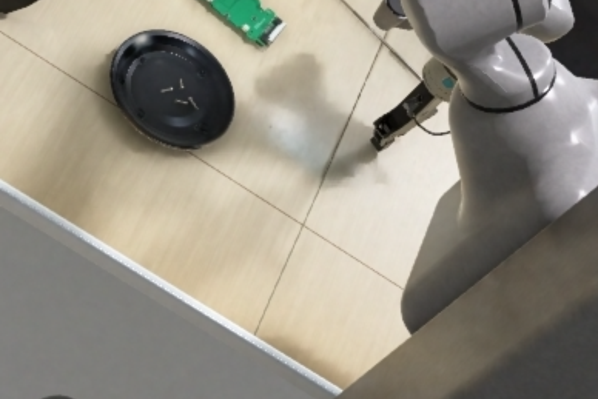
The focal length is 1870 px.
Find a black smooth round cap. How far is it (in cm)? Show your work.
Location: (128, 77)
Edges: (124, 41), (220, 138)
Apparent size = √((220 - 124)² + (138 - 41)²) = 136 px
True size ≈ 14.9 cm
Depth = focal length × true size / apparent size = 1870 × 14.9 / 136 = 204.9 cm
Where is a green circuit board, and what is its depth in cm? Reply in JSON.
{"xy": [239, 2], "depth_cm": 216.4}
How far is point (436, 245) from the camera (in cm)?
169.4
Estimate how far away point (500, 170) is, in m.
1.585
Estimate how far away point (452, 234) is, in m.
1.670
